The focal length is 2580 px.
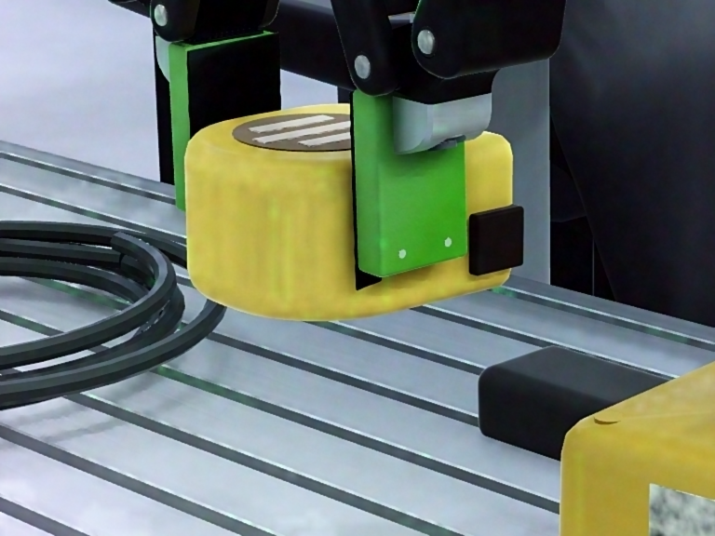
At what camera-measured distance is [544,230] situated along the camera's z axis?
3.871ft

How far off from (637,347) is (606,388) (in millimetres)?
92

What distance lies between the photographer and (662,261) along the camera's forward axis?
7.434 ft

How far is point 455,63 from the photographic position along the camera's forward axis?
474mm

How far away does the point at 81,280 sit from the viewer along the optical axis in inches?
29.70

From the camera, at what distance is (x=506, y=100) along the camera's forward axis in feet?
3.758

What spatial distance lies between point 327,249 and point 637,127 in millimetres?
1738

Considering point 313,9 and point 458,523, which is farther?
point 313,9

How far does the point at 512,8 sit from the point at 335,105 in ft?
0.299

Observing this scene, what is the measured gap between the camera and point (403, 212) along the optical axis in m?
0.506

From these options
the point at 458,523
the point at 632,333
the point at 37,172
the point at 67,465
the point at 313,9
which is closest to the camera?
the point at 458,523

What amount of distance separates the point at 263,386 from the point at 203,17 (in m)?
0.145

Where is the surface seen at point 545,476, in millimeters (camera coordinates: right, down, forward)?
(45, 50, 613)

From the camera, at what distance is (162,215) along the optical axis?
2.822ft

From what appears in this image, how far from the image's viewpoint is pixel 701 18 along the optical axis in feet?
7.273

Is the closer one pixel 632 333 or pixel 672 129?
pixel 632 333

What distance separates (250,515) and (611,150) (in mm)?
1672

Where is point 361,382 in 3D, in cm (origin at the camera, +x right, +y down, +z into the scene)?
(0.1, 3.1, 68.9)

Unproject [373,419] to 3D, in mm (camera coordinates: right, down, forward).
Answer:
(4, 38, 656)

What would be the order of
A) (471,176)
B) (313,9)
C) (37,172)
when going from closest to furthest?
(471,176)
(37,172)
(313,9)

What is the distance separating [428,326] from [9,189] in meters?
0.226

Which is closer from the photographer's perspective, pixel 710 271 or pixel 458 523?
pixel 458 523

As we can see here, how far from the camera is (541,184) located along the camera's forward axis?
3.846 feet
